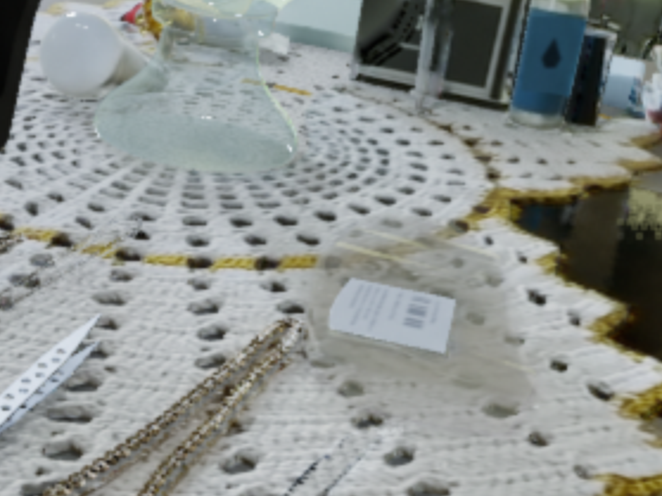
Measured point to point, the clear plastic bag at (421, 359) and the white light bulb at (86, 67) are 0.414 metres apart.
Between the white light bulb at (86, 67) and the point at (480, 447), the one lying at greater depth is the white light bulb at (86, 67).
Along the optical axis, the point at (565, 352) lies beyond the point at (271, 475) by 0.162 metres.
In the comparison between the point at (558, 153) and the clear plastic bag at (421, 359), the closer to the camera is the clear plastic bag at (421, 359).
From the camera's viewpoint, the closer of the point at (228, 200) and the point at (69, 323) is the point at (69, 323).
The point at (535, 257) has a depth from the camera of 0.747 metres.
